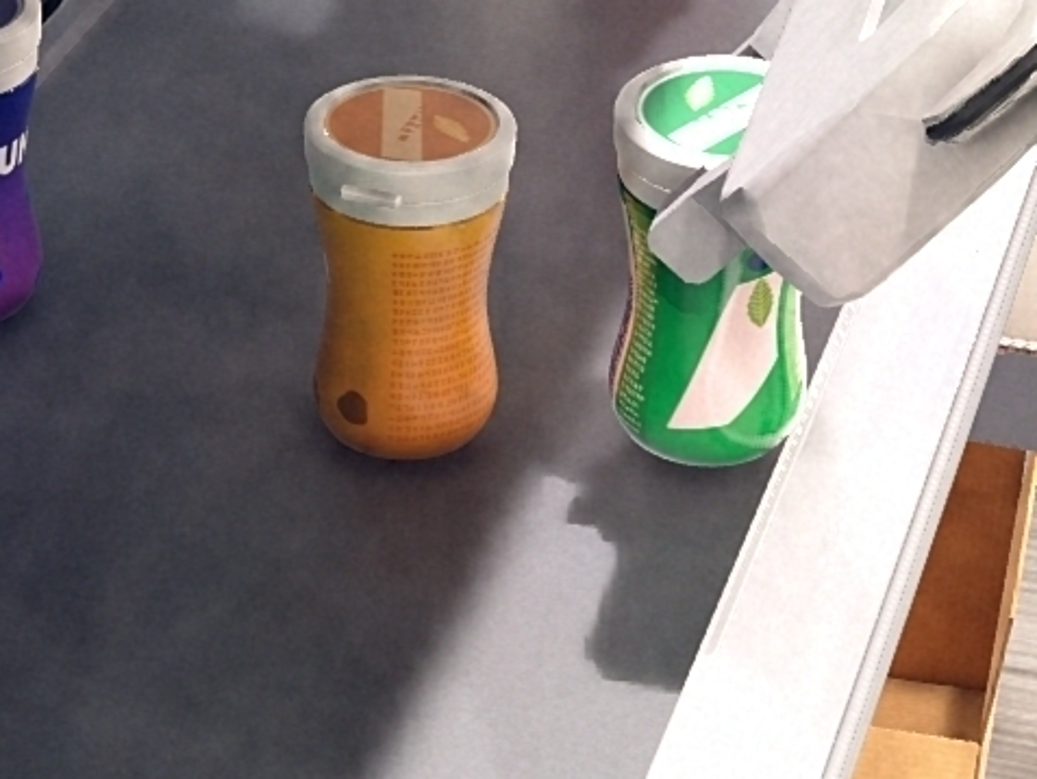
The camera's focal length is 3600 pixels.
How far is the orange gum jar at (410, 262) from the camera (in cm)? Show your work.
Physical size ≈ 9.3 cm
Opposite edges: (410, 76), (410, 459)
Apparent size = 459 − 76 = 383 px
Depth = focal length × physical size / apparent size = 3600 × 9.3 / 383 = 87.4 cm
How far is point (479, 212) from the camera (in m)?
0.855
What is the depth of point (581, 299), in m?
0.961
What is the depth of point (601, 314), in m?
0.955
